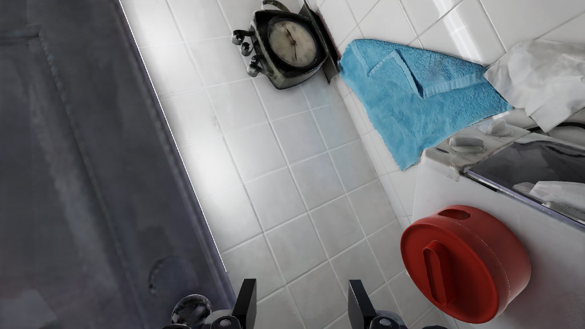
jaw tip to the round red container at pixel x=489, y=254 distance (inches): 8.9
the white crumpled paper towel at pixel x=544, y=79 left-right relation to gripper: right
the white crumpled paper towel at pixel x=544, y=79 offset above or below gripper aim (wrist camera) (inches): up: 6.4
gripper nearer the spot at pixel x=537, y=295 vs the spot at pixel x=182, y=259: spot at pixel x=182, y=259
end effector tip to the spot at pixel x=57, y=167 distance (inches): 8.7
